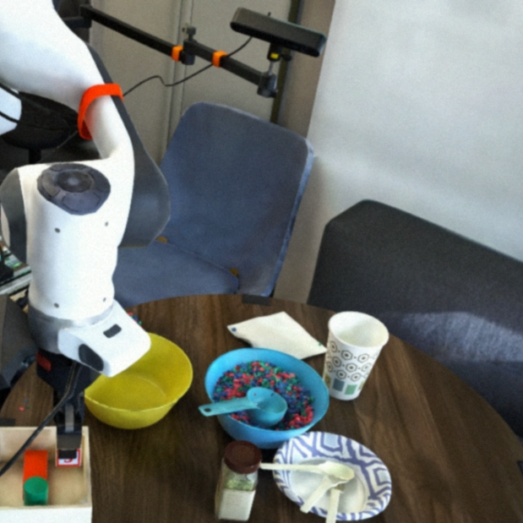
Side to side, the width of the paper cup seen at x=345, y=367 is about 7.3 cm.
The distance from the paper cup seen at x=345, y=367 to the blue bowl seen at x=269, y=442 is 17.9 cm.
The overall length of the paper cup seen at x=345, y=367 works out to 13.3 cm.
